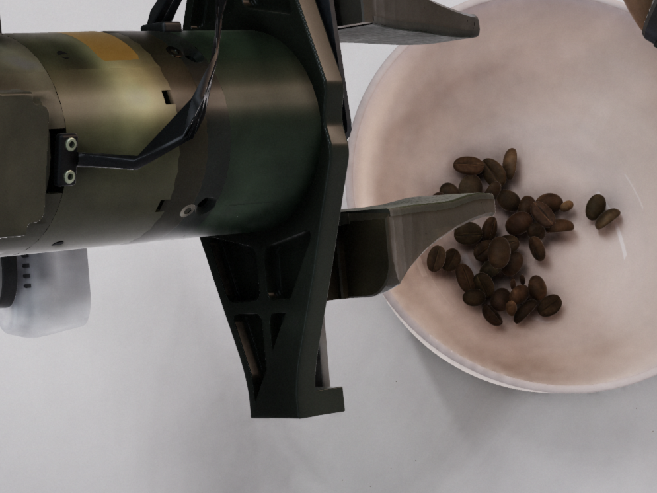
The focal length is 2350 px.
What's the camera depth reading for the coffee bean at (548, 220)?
Maybe 86.6 centimetres.
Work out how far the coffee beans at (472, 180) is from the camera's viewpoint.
The depth is 87.2 centimetres.
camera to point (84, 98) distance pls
Roughly 58.7 centimetres.
